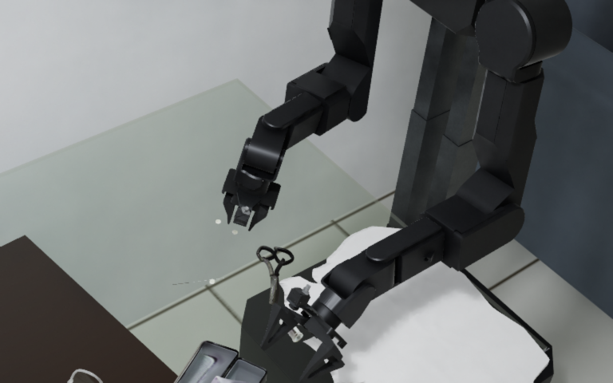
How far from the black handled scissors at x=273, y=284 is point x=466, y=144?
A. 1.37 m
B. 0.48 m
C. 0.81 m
B. 0.48 m

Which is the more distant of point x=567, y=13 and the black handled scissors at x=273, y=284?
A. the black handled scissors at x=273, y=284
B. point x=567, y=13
A. the black handled scissors at x=273, y=284

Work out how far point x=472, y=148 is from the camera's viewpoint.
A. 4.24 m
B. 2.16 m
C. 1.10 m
B. 2.16 m

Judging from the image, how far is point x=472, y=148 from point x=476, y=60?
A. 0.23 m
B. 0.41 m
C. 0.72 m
A. 0.23 m

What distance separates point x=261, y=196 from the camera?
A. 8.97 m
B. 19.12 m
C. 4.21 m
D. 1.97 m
D. 1.97 m

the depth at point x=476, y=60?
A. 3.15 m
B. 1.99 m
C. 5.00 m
B. 1.99 m

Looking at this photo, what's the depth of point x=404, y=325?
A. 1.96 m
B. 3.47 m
A. 1.96 m

